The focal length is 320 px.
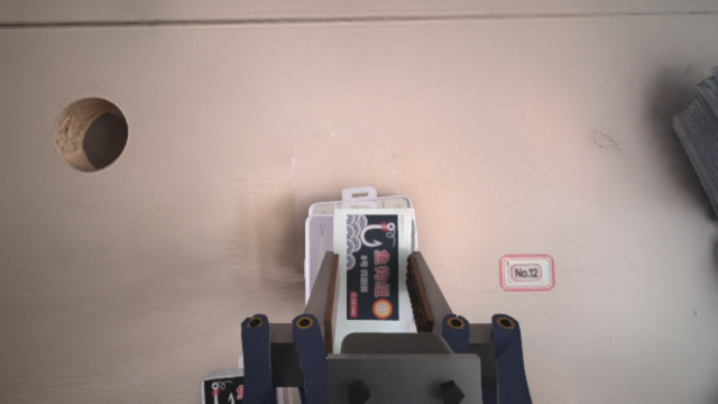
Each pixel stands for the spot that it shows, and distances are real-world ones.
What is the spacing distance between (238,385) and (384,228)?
139 millimetres

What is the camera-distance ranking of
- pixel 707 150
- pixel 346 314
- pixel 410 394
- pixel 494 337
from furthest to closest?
pixel 707 150
pixel 346 314
pixel 494 337
pixel 410 394

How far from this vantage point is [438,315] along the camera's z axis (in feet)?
0.417

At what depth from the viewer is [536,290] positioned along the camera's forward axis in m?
0.217

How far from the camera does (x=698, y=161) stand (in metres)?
0.216

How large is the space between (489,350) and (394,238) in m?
0.079

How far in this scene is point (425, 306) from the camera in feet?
0.437

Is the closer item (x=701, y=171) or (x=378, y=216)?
(x=378, y=216)

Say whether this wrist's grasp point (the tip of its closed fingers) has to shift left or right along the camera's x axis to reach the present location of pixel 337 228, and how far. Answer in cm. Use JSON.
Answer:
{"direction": "left", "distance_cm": 2.1}

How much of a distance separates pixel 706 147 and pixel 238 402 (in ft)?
1.154

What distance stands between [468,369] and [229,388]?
200 mm

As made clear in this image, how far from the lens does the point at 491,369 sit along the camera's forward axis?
0.118 meters

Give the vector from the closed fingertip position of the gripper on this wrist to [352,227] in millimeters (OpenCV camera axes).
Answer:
(-11, -23, 4)

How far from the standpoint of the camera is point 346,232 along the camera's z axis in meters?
0.183

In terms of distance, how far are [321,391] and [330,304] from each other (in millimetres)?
45

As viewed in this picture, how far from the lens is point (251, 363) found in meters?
0.100

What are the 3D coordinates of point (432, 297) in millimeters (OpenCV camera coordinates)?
(32, 42, 138)

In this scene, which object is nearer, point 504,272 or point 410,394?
point 410,394

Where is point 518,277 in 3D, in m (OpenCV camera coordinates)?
(0.110, 0.052, 0.217)

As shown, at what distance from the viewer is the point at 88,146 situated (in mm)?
296

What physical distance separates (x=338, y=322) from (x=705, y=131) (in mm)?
271

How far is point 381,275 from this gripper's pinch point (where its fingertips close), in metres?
0.007

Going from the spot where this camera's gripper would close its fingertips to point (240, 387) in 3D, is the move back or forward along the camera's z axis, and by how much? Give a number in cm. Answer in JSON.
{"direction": "forward", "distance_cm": 2.3}

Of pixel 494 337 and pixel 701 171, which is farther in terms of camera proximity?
pixel 701 171

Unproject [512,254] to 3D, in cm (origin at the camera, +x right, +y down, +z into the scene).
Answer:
(10.6, 3.6, 21.9)

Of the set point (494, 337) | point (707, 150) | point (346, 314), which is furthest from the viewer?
point (707, 150)

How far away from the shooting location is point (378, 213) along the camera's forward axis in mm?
183
